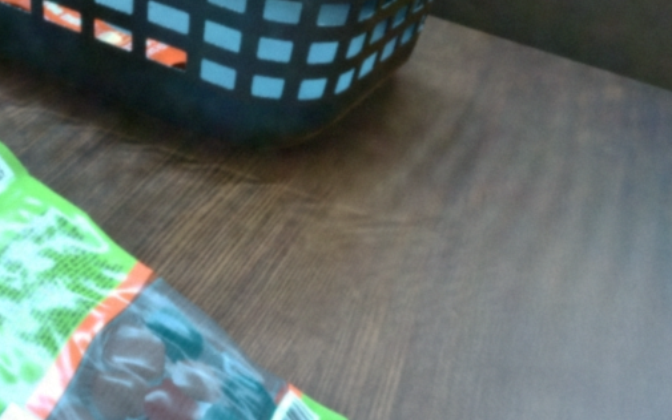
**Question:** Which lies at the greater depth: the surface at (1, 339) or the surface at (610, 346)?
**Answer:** the surface at (610, 346)

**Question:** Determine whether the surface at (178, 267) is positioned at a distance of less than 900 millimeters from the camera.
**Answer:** yes

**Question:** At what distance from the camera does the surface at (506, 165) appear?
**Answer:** 570 millimeters

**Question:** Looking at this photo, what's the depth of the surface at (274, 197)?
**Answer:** 483 millimeters

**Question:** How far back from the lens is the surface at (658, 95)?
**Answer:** 727 millimeters

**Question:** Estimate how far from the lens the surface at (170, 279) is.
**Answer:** 406 millimeters

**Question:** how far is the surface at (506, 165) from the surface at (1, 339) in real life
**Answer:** 369 millimeters

